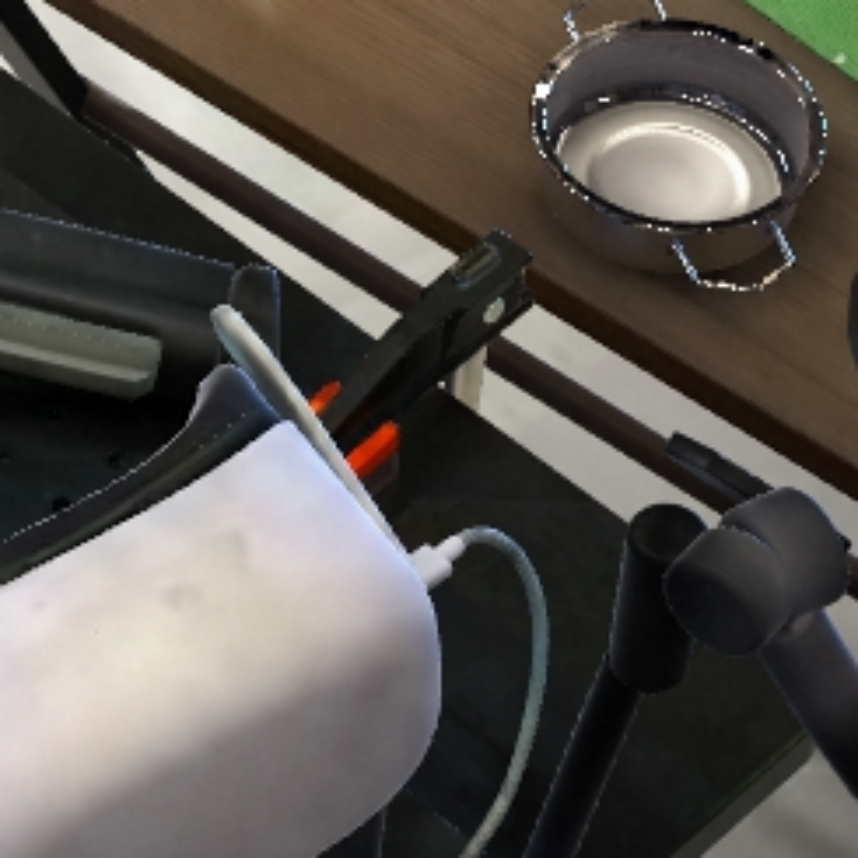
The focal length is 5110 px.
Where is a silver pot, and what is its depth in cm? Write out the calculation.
Position in the image: (716, 173)
Edge pixels: (532, 97), (815, 181)
Apparent size = √((815 - 532)² + (181 - 97)²) = 295 px
Real size ≈ 9.9 cm
Distance = focal length × real size / apparent size = 5110 × 9.9 / 295 = 171.5 cm
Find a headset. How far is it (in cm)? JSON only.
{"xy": [246, 730], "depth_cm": 131.3}
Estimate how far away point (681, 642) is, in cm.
129.2
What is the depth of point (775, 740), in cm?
149.5
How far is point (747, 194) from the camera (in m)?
1.74
